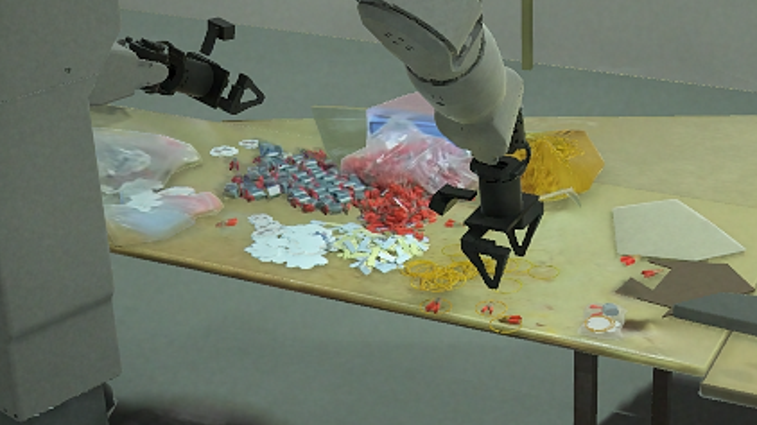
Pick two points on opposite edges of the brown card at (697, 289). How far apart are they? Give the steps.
Real size ≈ 20.0 cm
Opposite edges: (619, 287), (754, 292)
Size in the image = √((754 - 619)² + (292 - 287)²) = 135 px
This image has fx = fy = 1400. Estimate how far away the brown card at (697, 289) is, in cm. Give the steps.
Distance from the camera = focal length · real size / size in the image = 1400 · 20.0 / 135 = 207.4 cm
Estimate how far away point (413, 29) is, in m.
1.382
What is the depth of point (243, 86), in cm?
226.2
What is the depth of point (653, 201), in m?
2.347
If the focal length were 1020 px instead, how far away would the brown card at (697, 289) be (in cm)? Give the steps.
Distance from the camera = focal length · real size / size in the image = 1020 · 20.0 / 135 = 151.1 cm
